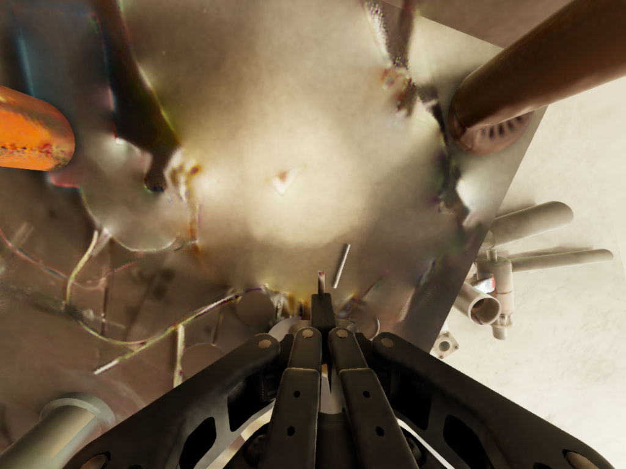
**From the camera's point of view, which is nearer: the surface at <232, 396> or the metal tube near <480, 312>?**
The surface at <232, 396> is in front.

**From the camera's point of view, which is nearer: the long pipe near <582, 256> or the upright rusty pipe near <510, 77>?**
The upright rusty pipe is in front.

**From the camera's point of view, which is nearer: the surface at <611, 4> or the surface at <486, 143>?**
The surface at <611, 4> is in front.

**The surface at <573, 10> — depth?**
The camera is 10.4 centimeters from the surface at <573, 10>.

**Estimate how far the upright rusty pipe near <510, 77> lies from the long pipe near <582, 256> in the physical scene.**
Looks like 144.2 centimeters.

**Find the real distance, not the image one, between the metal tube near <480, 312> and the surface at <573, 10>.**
Around 109.3 centimeters.

